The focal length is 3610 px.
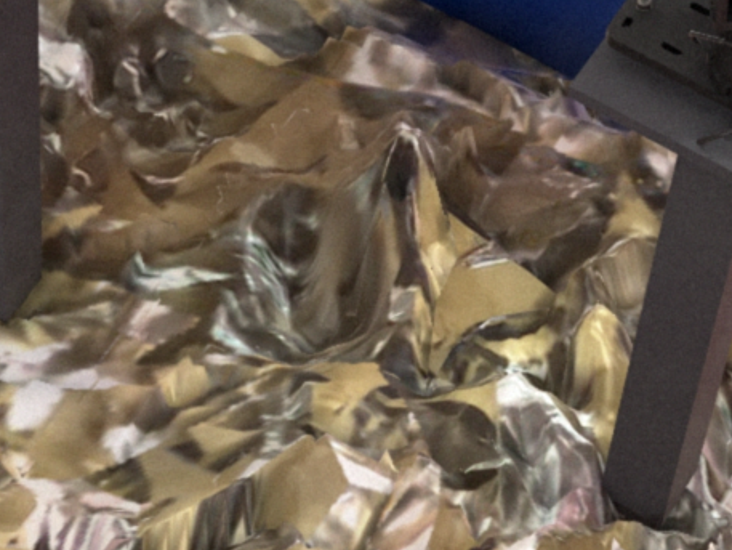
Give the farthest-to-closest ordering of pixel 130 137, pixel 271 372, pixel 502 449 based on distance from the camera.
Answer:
pixel 130 137 > pixel 271 372 > pixel 502 449

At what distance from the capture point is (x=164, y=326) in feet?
10.154

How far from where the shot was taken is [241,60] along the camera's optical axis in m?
3.325

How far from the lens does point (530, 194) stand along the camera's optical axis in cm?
304.8

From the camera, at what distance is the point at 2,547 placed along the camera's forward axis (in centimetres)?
296.7

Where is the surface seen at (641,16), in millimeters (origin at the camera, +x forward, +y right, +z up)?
(2412, 184, 172)

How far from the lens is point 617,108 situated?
240.8cm

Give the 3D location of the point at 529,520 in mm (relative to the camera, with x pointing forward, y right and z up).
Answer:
(2790, 126, -189)

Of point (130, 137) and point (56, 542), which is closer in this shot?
point (56, 542)

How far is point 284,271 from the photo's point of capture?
10.318 ft

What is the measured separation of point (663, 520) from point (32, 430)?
57.3cm

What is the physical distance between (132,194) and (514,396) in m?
0.517

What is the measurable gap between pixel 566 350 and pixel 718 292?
15.90 inches

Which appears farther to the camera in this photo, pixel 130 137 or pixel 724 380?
pixel 130 137

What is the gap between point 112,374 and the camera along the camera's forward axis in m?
3.076

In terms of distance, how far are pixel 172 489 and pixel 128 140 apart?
449 millimetres

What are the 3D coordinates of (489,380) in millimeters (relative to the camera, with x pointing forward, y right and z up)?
(2877, 98, -84)

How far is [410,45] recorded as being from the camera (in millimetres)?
3288

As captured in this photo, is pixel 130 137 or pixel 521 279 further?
pixel 130 137

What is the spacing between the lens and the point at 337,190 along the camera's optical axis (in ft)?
10.131

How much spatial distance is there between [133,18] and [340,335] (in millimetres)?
426

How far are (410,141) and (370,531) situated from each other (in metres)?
0.335

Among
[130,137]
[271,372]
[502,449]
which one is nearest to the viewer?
[502,449]
